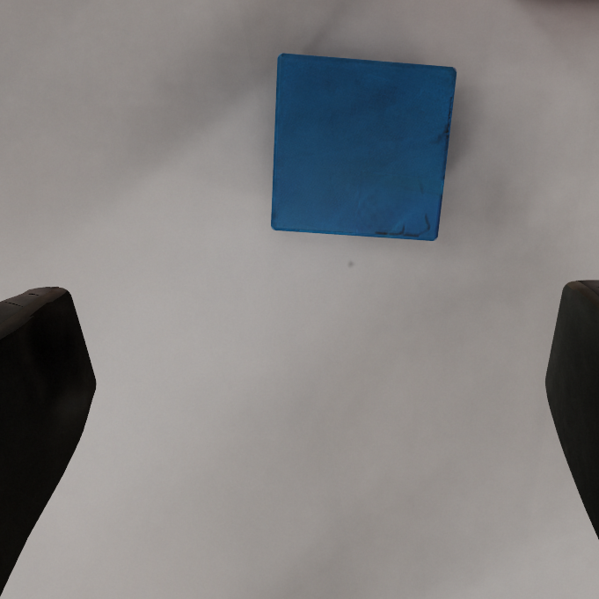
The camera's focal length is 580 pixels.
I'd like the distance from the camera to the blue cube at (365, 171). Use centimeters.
Approximately 16.2 cm.
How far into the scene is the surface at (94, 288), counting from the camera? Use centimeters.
Somewhere near 23.2 cm.
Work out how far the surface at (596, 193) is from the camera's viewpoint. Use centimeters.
20.9 cm or so.
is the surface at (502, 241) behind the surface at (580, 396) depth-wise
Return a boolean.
True
